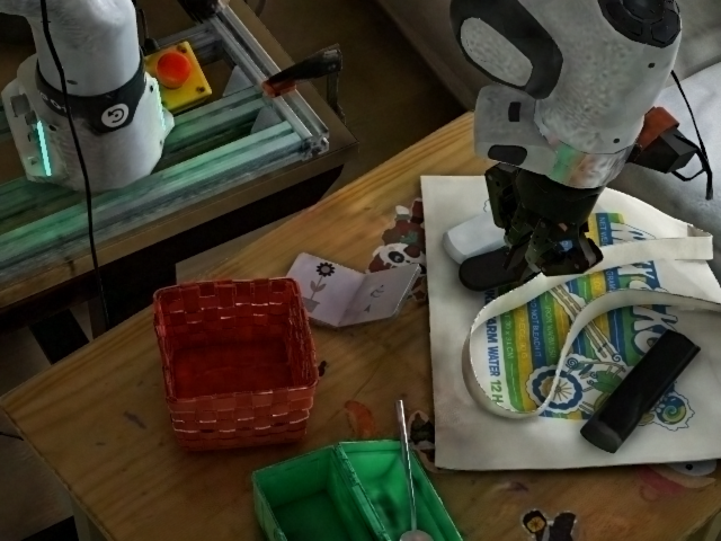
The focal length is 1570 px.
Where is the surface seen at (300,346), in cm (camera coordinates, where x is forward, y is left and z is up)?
(142.1, 5.5, -6.9)

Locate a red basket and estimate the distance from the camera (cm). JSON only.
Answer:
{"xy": [236, 366], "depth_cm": 145.8}

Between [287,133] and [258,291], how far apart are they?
0.52m

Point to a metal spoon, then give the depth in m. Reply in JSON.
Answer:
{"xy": [410, 537], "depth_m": 1.344}

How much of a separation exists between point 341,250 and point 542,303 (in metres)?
0.20

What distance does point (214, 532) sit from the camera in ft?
4.43

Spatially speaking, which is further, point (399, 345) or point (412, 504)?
point (399, 345)

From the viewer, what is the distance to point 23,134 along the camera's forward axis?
1838mm

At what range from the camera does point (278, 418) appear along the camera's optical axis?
1.37 metres

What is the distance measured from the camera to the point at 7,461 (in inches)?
98.16

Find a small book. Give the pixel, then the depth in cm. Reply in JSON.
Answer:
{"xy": [373, 296], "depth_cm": 148.4}

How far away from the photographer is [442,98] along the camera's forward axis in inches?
120.22

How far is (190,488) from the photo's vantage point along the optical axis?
1.38m

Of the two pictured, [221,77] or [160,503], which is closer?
[160,503]

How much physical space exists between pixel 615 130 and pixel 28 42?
997 mm

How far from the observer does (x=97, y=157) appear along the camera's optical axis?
5.792 feet

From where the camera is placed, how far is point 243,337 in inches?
57.99

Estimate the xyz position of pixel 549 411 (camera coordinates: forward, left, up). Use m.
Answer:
(1.436, -0.173, -0.130)

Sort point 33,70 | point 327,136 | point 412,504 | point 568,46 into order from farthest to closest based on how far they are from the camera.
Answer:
point 327,136 → point 33,70 → point 412,504 → point 568,46

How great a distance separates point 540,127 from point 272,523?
1.296ft
